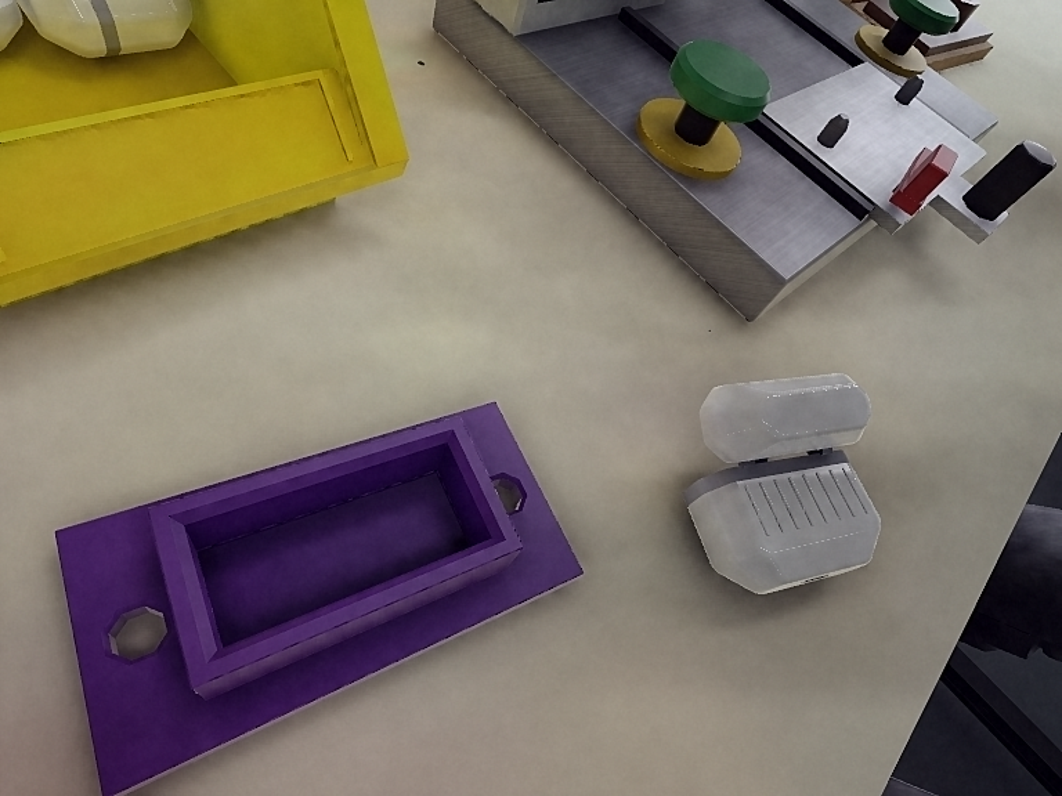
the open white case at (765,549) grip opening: 51mm
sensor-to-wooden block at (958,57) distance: 422mm
